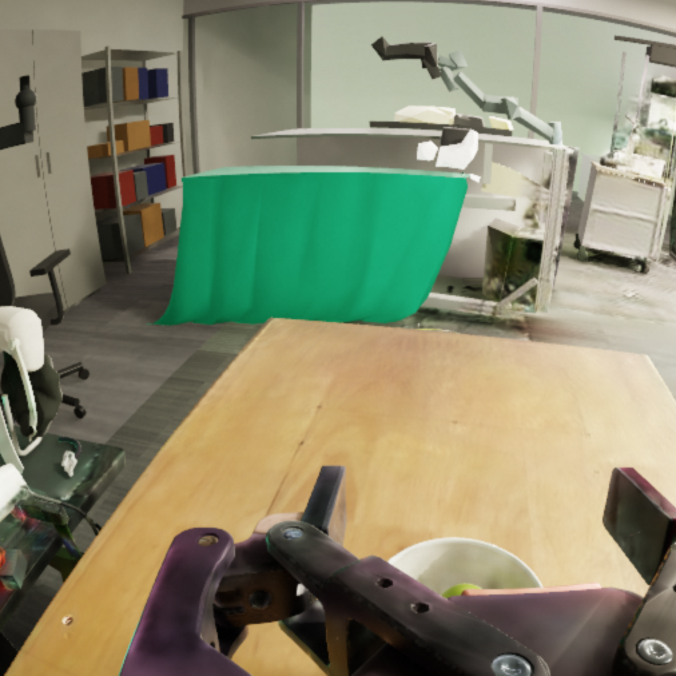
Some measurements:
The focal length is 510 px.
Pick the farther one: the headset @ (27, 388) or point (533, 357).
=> Point (533, 357)
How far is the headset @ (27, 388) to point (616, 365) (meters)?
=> 0.789 meters
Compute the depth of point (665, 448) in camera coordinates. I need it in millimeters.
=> 474 millimeters
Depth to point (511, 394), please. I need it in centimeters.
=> 58.5 centimeters
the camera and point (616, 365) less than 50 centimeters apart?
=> No
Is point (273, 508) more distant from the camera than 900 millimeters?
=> No
